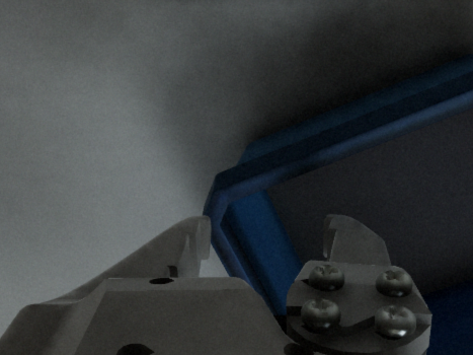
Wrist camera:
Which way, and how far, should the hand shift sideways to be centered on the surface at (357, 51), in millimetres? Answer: right 31 mm
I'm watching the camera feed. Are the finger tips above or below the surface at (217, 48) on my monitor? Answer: below
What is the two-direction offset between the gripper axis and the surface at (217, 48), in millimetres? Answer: left 18 mm; up 38 mm
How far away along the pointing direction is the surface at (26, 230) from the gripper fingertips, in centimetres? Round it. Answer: 7 cm
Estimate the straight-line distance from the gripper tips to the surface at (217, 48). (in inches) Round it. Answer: 3 in
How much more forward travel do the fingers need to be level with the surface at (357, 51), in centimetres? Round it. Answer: 7 cm
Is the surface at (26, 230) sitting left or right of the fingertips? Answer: left
